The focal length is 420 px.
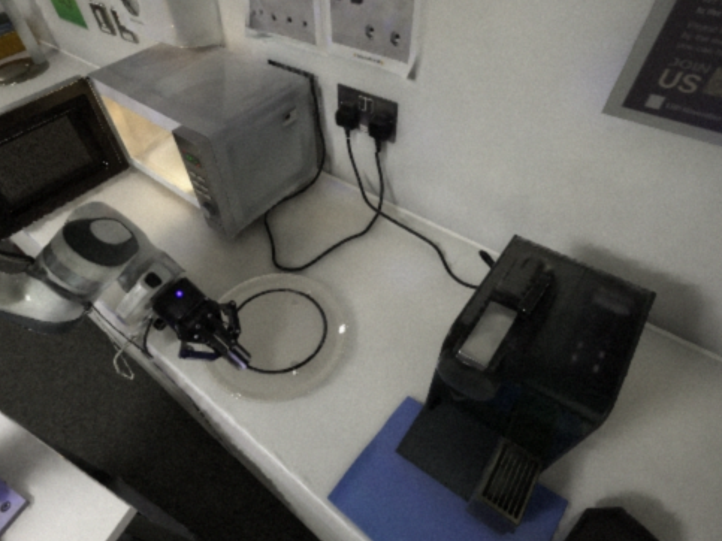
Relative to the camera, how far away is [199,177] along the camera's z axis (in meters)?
0.77

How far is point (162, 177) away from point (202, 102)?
0.28 metres

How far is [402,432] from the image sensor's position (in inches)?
25.28

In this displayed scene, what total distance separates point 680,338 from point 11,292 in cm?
103.1

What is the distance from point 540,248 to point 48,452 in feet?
3.04

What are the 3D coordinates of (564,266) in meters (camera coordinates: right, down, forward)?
(0.252, -0.005, 0.551)

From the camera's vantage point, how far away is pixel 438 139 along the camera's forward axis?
791mm

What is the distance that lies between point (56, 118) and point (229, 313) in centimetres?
63.6

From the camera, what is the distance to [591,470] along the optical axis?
0.62 metres

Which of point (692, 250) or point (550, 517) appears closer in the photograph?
point (550, 517)

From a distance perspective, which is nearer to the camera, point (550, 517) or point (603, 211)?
point (550, 517)

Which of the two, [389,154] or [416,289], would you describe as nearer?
[416,289]

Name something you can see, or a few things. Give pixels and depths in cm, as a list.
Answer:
- blue mat [387, 489]: 59.1 cm
- black coffee machine [582, 325]: 49.4 cm
- socket [365, 120]: 86.2 cm
- microwave glass plate [247, 384]: 68.0 cm

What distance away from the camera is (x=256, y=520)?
1336 mm

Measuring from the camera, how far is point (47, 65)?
1470 millimetres

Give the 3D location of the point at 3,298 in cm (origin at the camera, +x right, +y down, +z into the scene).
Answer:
(-46.1, 3.5, 50.0)

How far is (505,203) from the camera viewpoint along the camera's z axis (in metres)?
0.79

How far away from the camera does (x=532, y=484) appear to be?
20.88 inches
